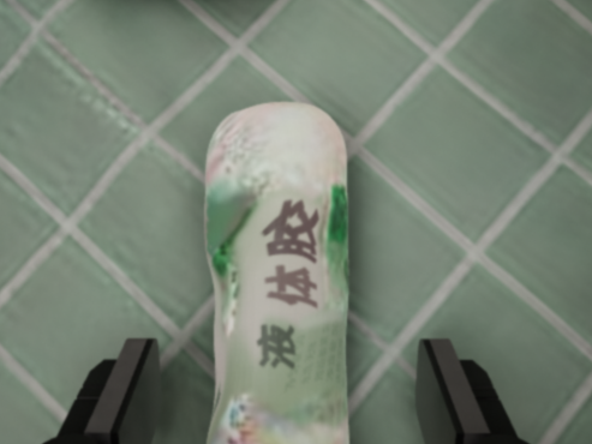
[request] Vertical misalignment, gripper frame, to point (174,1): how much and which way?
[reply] up by 3.3 inches
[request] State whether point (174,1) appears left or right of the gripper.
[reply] left
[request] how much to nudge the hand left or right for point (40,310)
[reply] left by 2.8 inches
